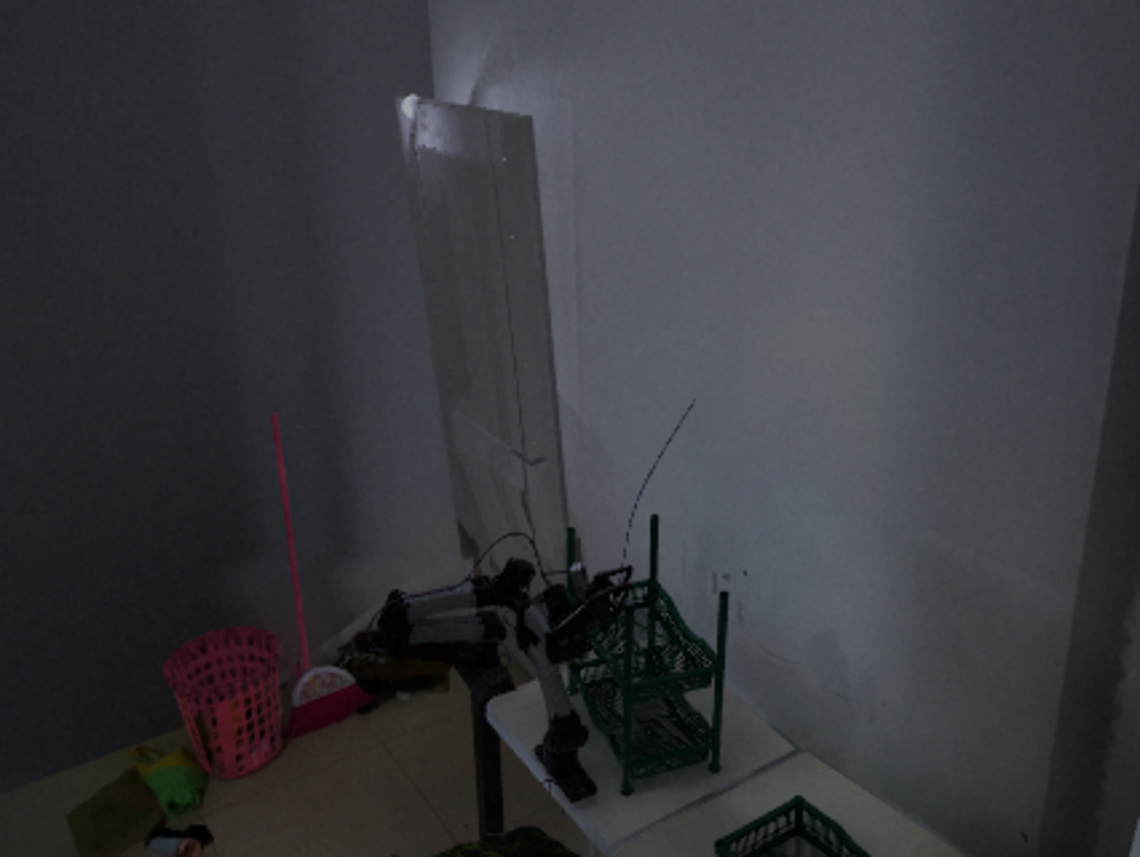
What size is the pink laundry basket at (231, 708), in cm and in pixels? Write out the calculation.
Actual size ≈ 47.2 cm
Edge pixels: (222, 630), (222, 775)
Size in the image = 775 - 630 = 145 px
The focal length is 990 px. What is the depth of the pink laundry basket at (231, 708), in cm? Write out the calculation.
Depth = focal length · actual size / size in the image = 990 · 47.2 / 145 = 322.3 cm
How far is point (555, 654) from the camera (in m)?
2.10
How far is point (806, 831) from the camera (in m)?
2.09
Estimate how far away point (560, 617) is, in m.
2.08
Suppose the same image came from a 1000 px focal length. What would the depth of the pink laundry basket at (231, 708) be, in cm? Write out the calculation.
Depth = focal length · actual size / size in the image = 1000 · 47.2 / 145 = 325.5 cm
